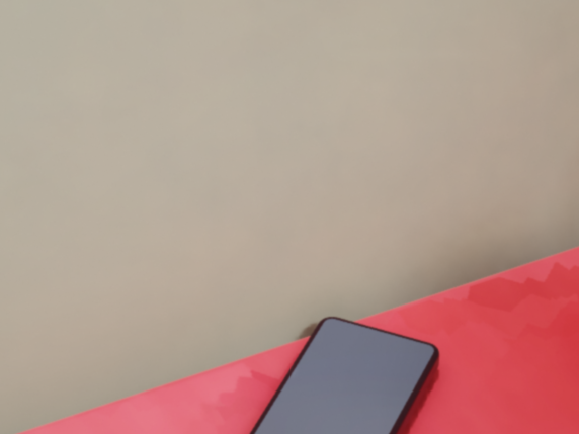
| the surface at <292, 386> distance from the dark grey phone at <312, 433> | 3.9 centimetres |
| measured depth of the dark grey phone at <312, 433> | 115.4 centimetres |
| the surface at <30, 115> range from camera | 107.8 centimetres |
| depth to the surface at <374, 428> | 115.7 centimetres |
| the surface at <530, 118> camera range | 124.8 centimetres |
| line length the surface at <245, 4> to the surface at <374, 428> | 24.3 centimetres |
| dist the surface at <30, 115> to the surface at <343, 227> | 23.0 centimetres |
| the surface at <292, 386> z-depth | 118.3 centimetres |
